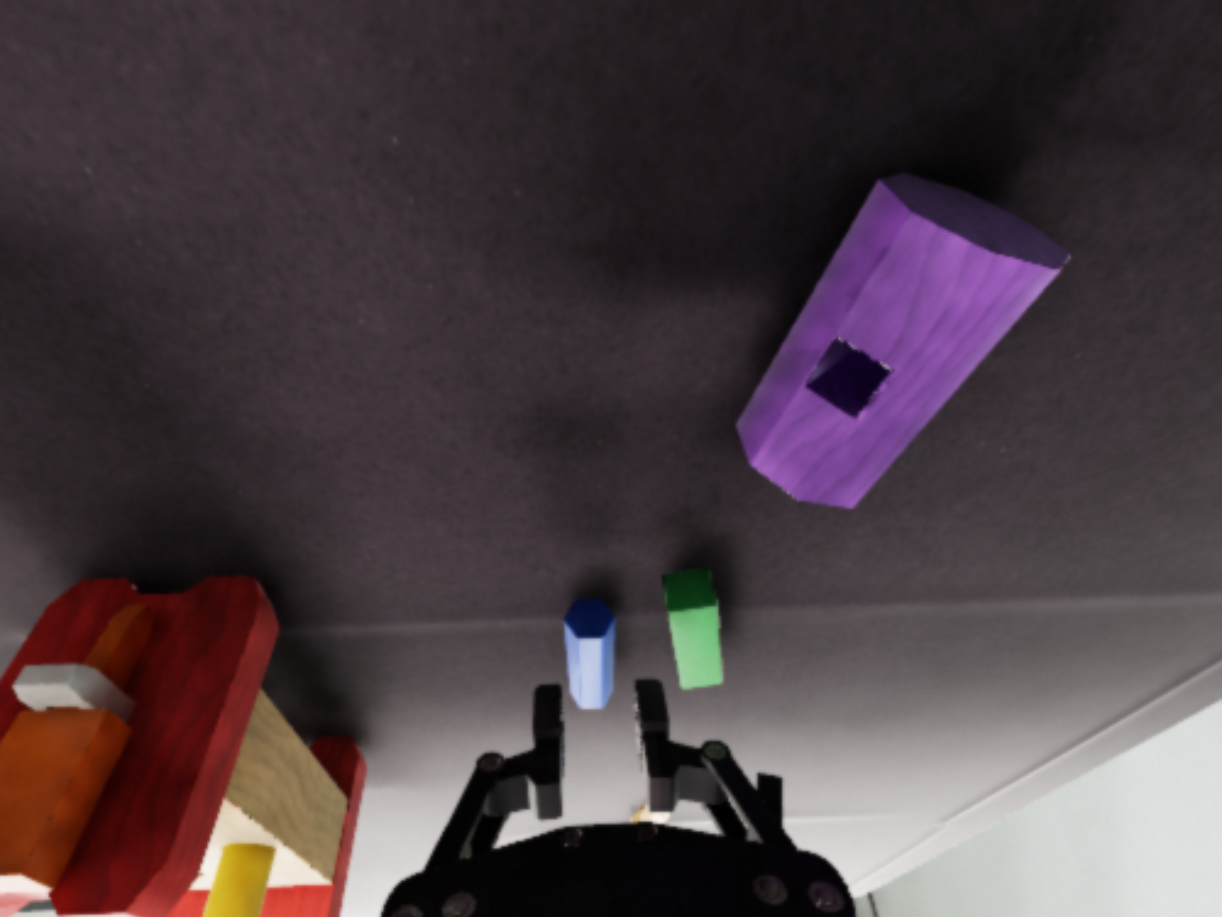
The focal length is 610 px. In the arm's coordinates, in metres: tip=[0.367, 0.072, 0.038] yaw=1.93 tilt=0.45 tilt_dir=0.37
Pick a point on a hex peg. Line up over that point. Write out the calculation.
Hex peg: pixel (580, 632)
Spot straight below the gripper: (594, 651)
Offset right in the image ~ -0.004 m
Offset up in the image ~ 0.009 m
Image right, in the arm's axes = (cos(yaw), sin(yaw)) = (cos(1.93), sin(1.93)) = (-0.352, 0.936)
Image up, in the arm's axes = (-sin(yaw), cos(yaw)) = (-0.936, -0.352)
Move = offset right * image right + offset up * image up = -0.004 * (-0.352, 0.936) + 0.009 * (-0.936, -0.352) = (-0.007, -0.007) m
Target = tip + move = (0.367, 0.072) + (-0.007, -0.007) = (0.360, 0.065) m
Length of the move = sqrt((-0.007)**2 + (-0.007)**2) = 0.010 m
Lined up to begin with (within 0.02 m)? 0.010 < 0.02, so yes
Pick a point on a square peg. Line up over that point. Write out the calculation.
Square peg: pixel (692, 663)
Spot straight below the gripper: (594, 651)
Offset right in the image ~ 0.033 m
Offset up in the image ~ -0.012 m
Image right, in the arm's axes = (cos(yaw), sin(yaw)) = (cos(1.93), sin(1.93)) = (-0.352, 0.936)
Image up, in the arm's axes = (-sin(yaw), cos(yaw)) = (-0.936, -0.352)
Move = offset right * image right + offset up * image up = 0.033 * (-0.352, 0.936) + (-0.012) * (-0.936, -0.352) = (0.000, 0.035) m
Target = tip + move = (0.367, 0.072) + (0.000, 0.035) = (0.367, 0.107) m
Length of the move = sqrt(0.000**2 + 0.035**2) = 0.035 m
Lined up to begin with (within 0.02 m)? 0.035 >= 0.02, so no
